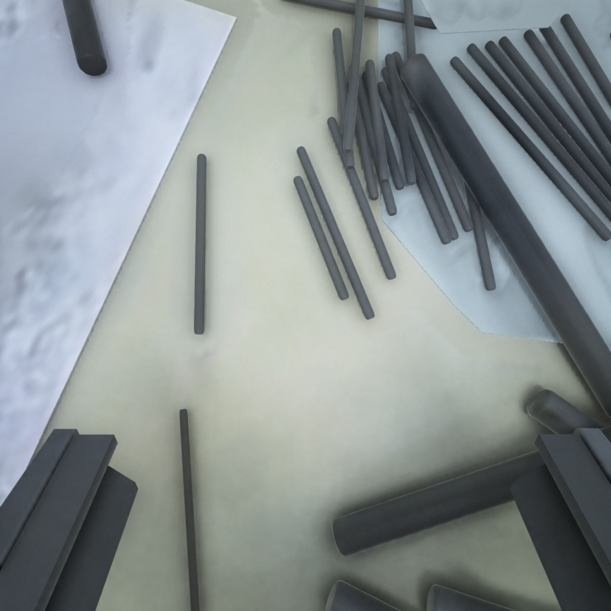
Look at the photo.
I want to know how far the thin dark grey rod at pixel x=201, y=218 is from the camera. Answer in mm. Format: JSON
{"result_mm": 153}

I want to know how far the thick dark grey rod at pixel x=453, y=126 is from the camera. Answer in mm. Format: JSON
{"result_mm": 147}

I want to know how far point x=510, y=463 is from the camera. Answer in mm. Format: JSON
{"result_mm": 124}

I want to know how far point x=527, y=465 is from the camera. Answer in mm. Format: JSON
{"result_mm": 121}

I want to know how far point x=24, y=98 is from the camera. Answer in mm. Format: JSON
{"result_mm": 167}

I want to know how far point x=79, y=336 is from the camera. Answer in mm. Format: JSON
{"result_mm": 145}

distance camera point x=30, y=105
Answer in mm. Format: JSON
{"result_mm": 166}

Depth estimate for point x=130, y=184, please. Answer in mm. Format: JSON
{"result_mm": 158}

